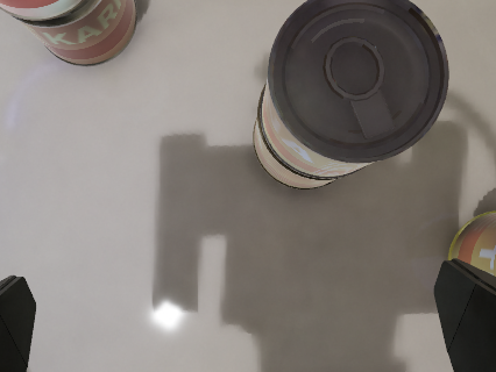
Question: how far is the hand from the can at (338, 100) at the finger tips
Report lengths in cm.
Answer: 9.0 cm

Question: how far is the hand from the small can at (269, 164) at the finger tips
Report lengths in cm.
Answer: 19.1 cm

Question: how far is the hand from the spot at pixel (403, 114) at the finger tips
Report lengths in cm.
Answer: 9.6 cm

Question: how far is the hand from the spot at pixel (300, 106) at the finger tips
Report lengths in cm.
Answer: 8.5 cm

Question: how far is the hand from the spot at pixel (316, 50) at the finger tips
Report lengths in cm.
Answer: 9.6 cm

